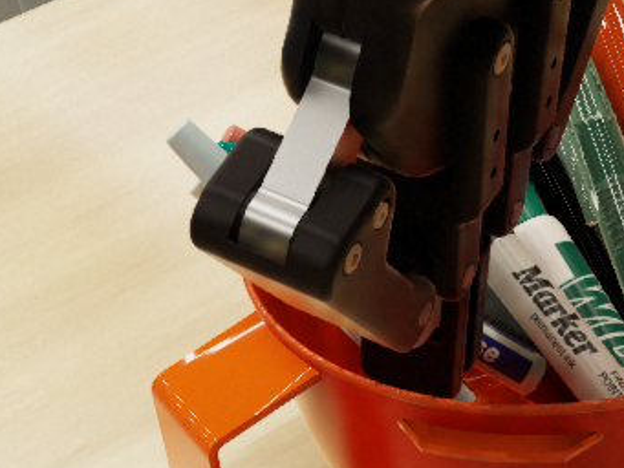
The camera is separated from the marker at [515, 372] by 42.2 cm.
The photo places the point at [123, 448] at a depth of 48.2 cm.
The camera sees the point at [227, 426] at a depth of 36.9 cm.
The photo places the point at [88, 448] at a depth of 48.4 cm.
